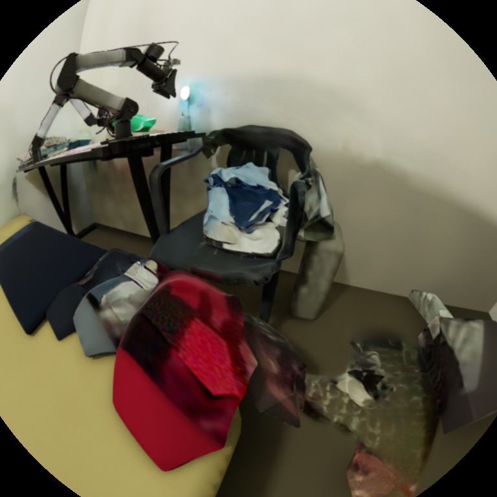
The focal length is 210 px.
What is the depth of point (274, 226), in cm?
72.0
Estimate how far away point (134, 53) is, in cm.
39.2
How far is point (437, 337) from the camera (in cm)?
62.6
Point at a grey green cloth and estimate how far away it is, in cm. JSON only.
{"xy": [318, 214], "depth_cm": 60.7}
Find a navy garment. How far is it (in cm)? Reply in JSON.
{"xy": [245, 197], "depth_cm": 74.1}
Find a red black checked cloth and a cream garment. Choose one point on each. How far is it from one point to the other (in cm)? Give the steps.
Red black checked cloth: pixel (204, 375), depth ≈ 26.1 cm
Cream garment: pixel (237, 237), depth ≈ 65.5 cm
Offset across the image ≈ 22.4 cm
Depth offset = 65.5 − 26.1 = 39.4 cm
Total distance = √(offset across the image² + depth offset²) = √(22.4² + 39.4²) = 45.3 cm
